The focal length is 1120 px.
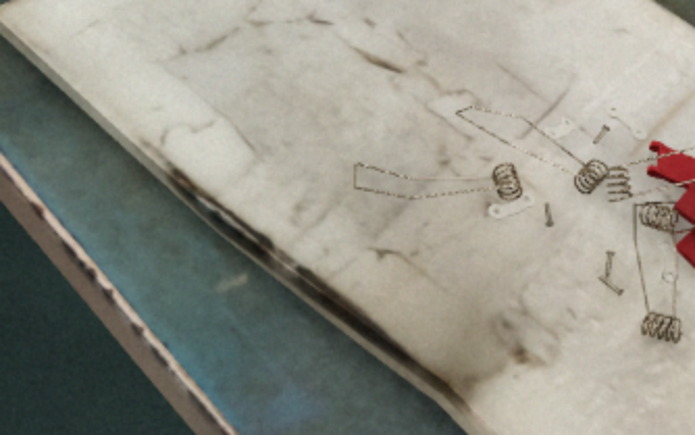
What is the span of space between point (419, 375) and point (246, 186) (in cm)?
9.5

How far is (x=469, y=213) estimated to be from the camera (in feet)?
1.42

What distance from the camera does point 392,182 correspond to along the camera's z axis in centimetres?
43.4

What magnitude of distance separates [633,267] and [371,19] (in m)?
0.15

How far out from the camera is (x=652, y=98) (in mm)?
490

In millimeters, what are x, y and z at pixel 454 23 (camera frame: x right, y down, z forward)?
(48, -86, 495)

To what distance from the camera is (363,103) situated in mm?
456

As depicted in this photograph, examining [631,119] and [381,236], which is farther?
[631,119]

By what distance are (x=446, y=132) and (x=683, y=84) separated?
0.12 metres

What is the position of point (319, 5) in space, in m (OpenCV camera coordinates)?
(-0.012, -0.091, 0.484)

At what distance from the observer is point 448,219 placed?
428mm

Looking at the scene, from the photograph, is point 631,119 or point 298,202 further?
point 631,119

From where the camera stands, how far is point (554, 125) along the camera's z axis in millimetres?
468

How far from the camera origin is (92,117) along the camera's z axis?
43.2 cm

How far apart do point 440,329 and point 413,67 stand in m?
0.13

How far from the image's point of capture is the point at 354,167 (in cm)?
43.0

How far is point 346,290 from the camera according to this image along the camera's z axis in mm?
400

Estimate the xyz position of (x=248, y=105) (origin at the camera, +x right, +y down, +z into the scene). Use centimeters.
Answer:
(-3.8, -4.4, 44.4)

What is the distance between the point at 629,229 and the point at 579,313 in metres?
0.05
